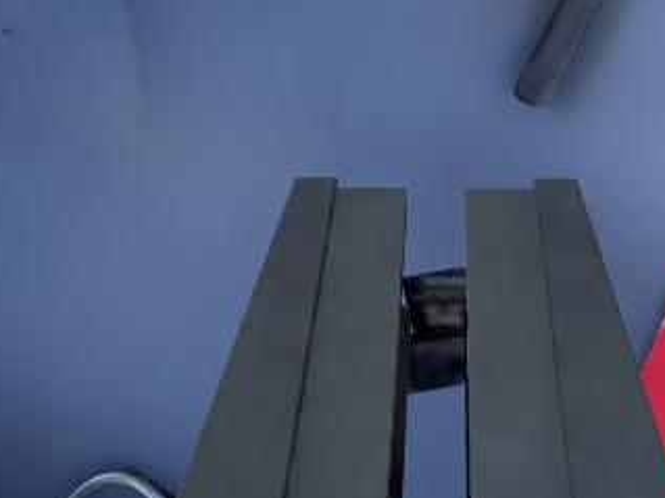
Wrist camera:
Would pixel column 447, row 417 be more than 16 centimetres from the camera in this shot? (yes/no)
yes
Kindly provide the distance between pixel column 657, row 132 and pixel column 413, row 201. Give it in cm. Number only.
5.2
Which has more distance from the camera: pixel column 309, row 313 or pixel column 657, row 132?
pixel column 657, row 132
Please compute the straight-line distance between pixel column 355, row 430 and pixel column 447, row 417. Give it in cm. Number only.
15.1
